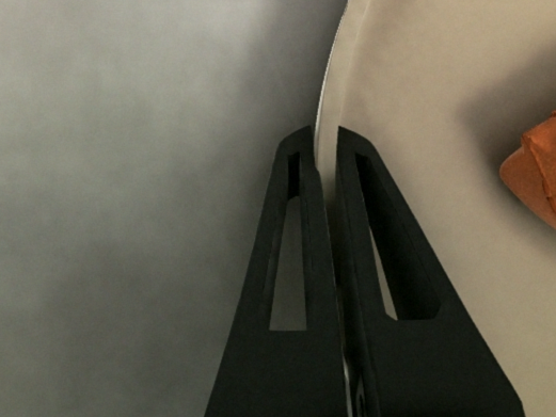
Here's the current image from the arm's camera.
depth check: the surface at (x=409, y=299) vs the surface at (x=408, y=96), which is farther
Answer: the surface at (x=408, y=96)
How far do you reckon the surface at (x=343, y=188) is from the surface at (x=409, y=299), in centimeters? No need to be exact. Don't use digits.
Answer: two centimetres
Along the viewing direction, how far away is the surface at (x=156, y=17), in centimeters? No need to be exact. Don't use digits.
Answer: fourteen centimetres
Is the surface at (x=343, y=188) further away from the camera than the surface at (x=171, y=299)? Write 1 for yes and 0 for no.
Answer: 0
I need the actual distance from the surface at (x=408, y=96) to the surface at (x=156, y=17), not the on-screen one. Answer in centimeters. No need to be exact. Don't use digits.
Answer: seven centimetres
